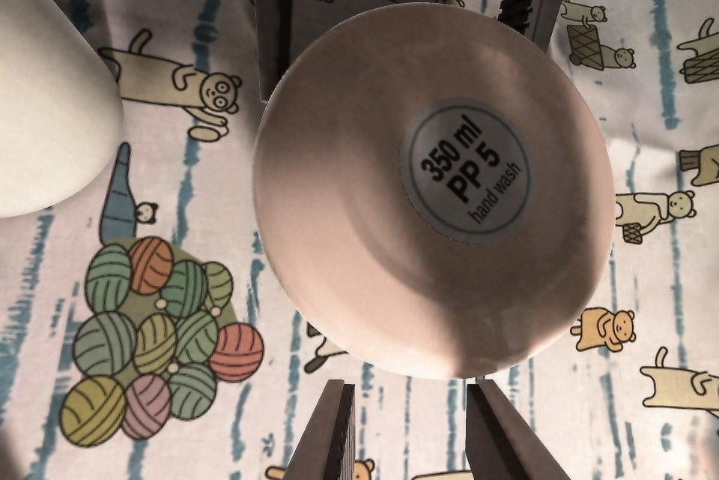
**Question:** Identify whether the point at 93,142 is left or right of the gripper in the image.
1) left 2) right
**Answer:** 1) left

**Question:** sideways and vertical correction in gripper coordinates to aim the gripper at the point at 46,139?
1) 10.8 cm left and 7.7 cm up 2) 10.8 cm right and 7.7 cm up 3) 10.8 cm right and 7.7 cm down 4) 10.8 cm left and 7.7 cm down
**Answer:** 1) 10.8 cm left and 7.7 cm up

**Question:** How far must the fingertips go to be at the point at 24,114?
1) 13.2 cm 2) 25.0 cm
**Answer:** 1) 13.2 cm

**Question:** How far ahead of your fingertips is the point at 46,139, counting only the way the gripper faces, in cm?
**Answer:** 1.8 cm

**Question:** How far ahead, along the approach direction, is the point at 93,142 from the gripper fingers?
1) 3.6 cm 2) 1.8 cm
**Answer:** 1) 3.6 cm

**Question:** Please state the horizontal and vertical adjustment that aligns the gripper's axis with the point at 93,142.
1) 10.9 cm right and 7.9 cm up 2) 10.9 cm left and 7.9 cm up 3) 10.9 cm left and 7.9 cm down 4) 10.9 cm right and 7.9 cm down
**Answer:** 2) 10.9 cm left and 7.9 cm up

